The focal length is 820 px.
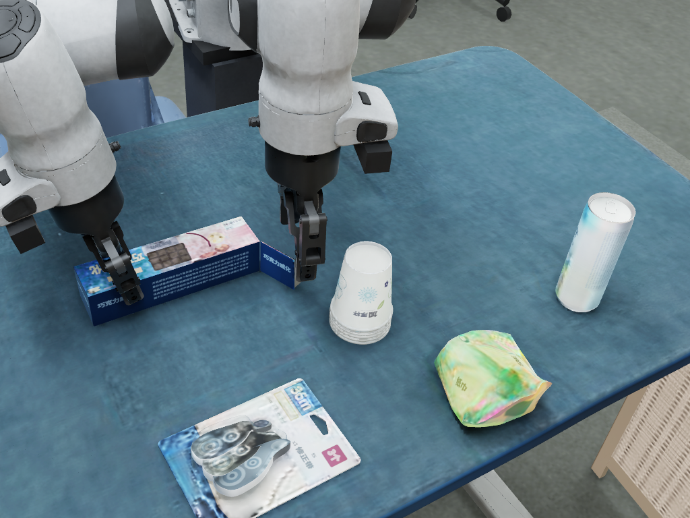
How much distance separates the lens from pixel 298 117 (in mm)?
739

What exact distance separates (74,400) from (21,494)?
0.112m

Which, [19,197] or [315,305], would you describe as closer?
[19,197]

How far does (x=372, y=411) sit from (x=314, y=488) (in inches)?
4.39

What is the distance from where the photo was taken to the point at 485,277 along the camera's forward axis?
1.038m

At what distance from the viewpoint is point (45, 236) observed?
3.379 ft

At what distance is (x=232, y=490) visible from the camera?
76.2cm

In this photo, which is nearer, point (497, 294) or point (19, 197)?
point (19, 197)

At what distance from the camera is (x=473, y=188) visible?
1171 millimetres

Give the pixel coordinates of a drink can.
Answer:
(578,272)

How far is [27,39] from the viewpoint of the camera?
683 mm

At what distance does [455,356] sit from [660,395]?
0.750 metres

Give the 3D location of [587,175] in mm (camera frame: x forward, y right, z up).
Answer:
(1217, 358, 124)

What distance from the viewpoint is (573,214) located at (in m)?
1.146

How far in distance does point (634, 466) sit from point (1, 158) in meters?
1.292

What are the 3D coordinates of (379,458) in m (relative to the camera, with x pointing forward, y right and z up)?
(0.831, 0.035, -0.202)

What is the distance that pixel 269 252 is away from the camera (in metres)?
0.982
